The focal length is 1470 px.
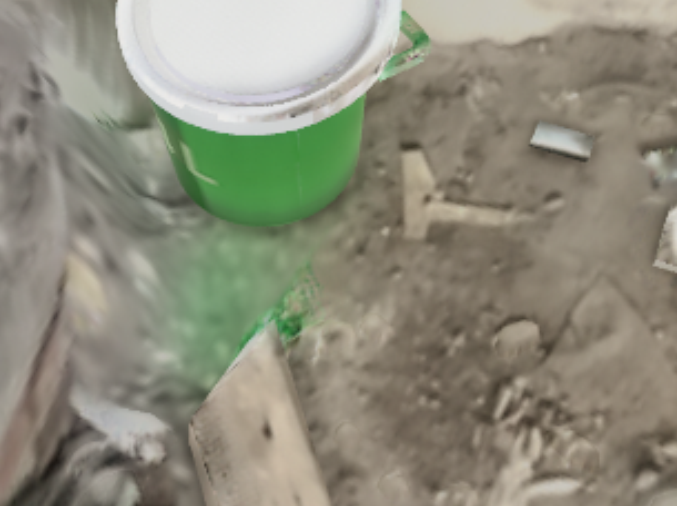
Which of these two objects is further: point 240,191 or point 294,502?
point 240,191

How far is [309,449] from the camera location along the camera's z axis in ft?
3.648

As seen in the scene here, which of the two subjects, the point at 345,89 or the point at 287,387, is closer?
the point at 345,89

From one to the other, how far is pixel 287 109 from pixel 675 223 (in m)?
0.373

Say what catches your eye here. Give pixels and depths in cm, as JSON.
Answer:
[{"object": "small silvery slab", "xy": [544, 140], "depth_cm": 128.5}]

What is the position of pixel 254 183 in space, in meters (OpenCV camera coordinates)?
(-0.068, -0.056, 1.178)

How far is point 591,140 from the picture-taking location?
50.71 inches

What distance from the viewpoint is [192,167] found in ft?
3.909

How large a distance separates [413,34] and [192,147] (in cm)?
19.4

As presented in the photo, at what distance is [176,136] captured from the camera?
1.157 meters

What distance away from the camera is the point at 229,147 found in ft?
3.699

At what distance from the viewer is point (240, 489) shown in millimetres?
1075

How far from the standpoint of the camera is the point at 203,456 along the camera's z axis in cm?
109.6

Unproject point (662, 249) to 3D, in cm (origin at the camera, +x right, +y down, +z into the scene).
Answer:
(26.5, -0.3, 123.7)

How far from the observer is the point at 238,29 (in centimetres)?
110.2

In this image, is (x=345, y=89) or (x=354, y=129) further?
(x=354, y=129)

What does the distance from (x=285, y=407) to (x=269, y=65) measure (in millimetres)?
260

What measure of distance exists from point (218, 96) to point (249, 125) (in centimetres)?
3.7
